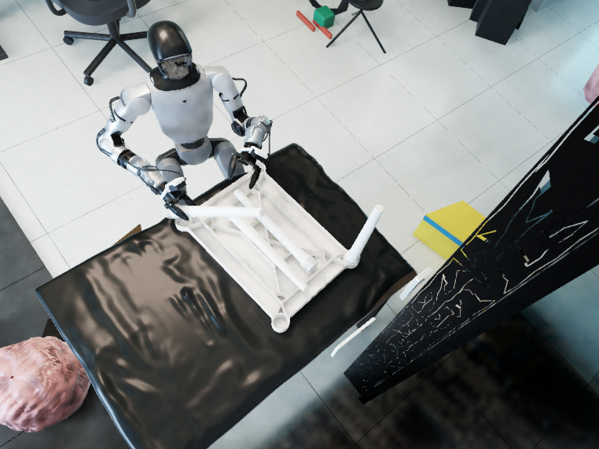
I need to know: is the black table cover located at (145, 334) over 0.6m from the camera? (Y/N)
Y.
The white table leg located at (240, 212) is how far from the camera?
About 1.43m.
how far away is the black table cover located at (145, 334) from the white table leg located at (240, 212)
About 0.51m.
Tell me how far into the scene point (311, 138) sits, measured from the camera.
About 2.91m.
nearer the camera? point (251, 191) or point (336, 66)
Point (251, 191).
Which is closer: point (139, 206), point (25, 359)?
Point (25, 359).
